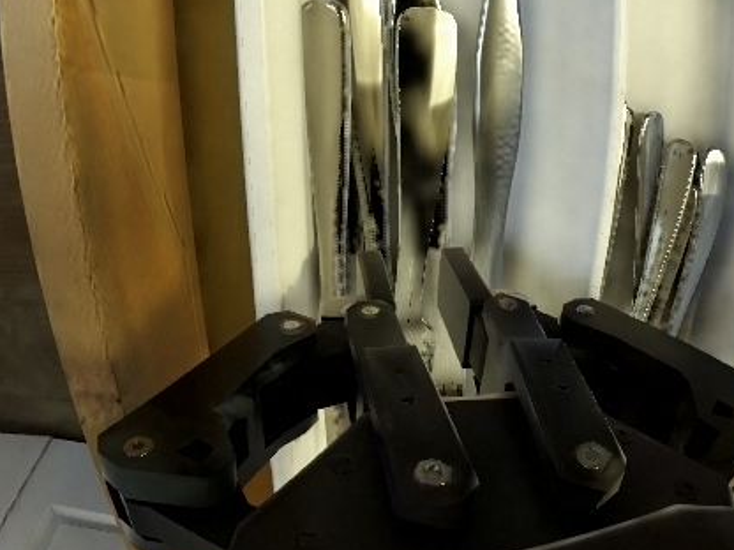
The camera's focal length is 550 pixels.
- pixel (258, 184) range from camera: 132 mm
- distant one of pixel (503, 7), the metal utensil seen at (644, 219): the metal utensil seen at (644, 219)
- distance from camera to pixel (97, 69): 104 mm
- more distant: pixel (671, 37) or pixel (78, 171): pixel (671, 37)
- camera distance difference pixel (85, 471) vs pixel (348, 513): 971 mm
